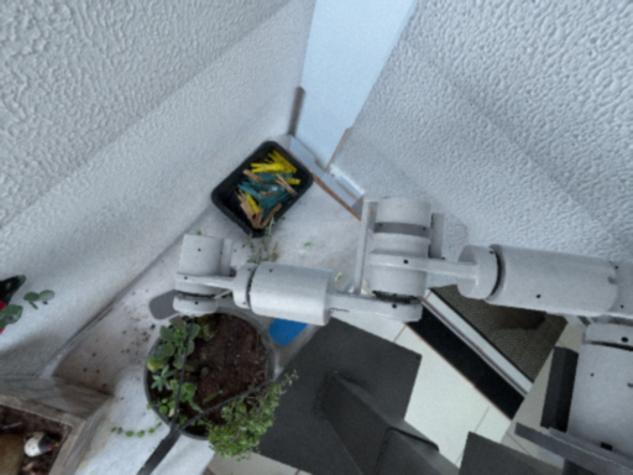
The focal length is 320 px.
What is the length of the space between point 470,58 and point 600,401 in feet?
1.605

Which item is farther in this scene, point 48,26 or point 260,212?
point 260,212

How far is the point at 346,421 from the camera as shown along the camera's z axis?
3.179 feet

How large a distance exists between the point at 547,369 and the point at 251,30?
2189 mm

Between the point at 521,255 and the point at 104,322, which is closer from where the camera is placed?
the point at 521,255

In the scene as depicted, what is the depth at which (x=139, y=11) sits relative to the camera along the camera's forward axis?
0.323m

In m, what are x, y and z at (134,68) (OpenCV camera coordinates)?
(-0.208, -0.192, 0.367)

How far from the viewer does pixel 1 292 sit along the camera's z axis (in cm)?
44.1

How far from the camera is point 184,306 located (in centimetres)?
42.2

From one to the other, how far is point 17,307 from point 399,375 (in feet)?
4.247

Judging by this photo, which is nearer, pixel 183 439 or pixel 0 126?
pixel 0 126

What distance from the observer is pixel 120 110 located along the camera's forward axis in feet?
1.295

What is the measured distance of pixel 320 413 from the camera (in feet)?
4.126

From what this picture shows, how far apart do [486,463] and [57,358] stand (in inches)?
33.74

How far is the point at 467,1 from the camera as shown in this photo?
437mm

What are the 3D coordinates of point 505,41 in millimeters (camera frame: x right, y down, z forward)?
(258, -268, 440)

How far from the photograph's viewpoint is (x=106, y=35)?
313mm
